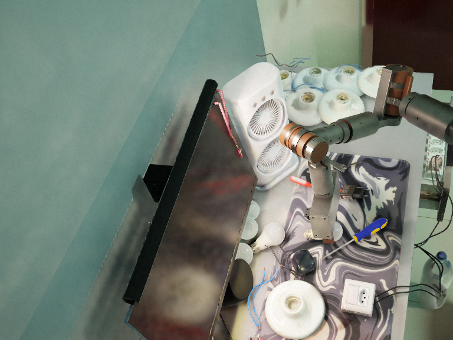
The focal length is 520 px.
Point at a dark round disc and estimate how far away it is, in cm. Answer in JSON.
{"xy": [242, 279], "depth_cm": 125.0}
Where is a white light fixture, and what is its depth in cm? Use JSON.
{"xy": [305, 113], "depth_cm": 157.8}
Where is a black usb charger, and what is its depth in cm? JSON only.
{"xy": [349, 195], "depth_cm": 135.7}
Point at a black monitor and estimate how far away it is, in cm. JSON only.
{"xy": [203, 199], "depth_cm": 108.3}
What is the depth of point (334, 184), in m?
1.202
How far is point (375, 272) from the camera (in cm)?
124.2
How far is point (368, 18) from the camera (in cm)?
233.2
